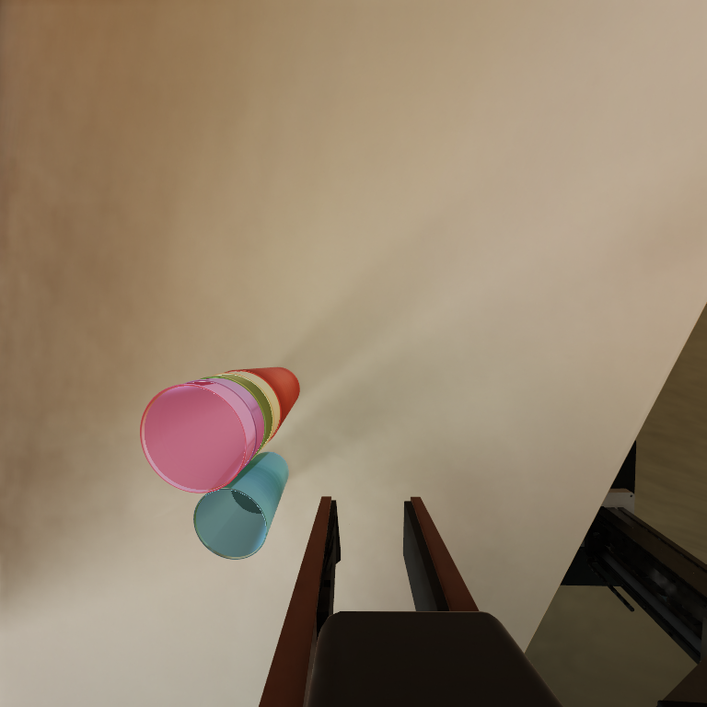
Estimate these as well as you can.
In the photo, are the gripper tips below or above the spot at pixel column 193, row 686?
In the photo, the gripper tips are above the spot at pixel column 193, row 686.

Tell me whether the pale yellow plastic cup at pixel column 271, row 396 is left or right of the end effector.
In this image, the pale yellow plastic cup at pixel column 271, row 396 sits on the gripper's left.

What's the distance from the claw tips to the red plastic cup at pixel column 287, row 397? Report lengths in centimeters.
The red plastic cup at pixel column 287, row 397 is located 14.2 centimetres from the end effector's fingertips.

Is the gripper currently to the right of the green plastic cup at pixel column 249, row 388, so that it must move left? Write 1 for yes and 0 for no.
1

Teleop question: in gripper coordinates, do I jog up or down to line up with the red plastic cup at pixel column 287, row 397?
To aim directly at the red plastic cup at pixel column 287, row 397, the end effector must shift, in its own frame, up.

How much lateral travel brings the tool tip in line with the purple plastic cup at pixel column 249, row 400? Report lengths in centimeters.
Centering the tool tip on the purple plastic cup at pixel column 249, row 400 calls for a sideways translation of 8.2 centimetres left.

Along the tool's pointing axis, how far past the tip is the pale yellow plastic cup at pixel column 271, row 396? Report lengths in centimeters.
The approach-axis offset between the TCP and the pale yellow plastic cup at pixel column 271, row 396 is 8.9 centimetres.

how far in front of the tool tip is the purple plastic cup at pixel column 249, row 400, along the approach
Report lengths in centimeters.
The axial distance from the jaws to the purple plastic cup at pixel column 249, row 400 is 6.2 centimetres.

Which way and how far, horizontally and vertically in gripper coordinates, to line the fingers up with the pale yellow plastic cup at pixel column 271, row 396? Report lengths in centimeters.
In the gripper's own frame, pointing the fingers straight at the pale yellow plastic cup at pixel column 271, row 396 calls for a shift of 7.7 centimetres left and 3.1 centimetres up.

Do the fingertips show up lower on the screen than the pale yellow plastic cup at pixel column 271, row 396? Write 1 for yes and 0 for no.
1.

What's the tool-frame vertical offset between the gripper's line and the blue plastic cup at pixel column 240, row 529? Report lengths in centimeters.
In the tool frame, the up-or-down offset from the tool line to the blue plastic cup at pixel column 240, row 529 is 13.3 centimetres down.

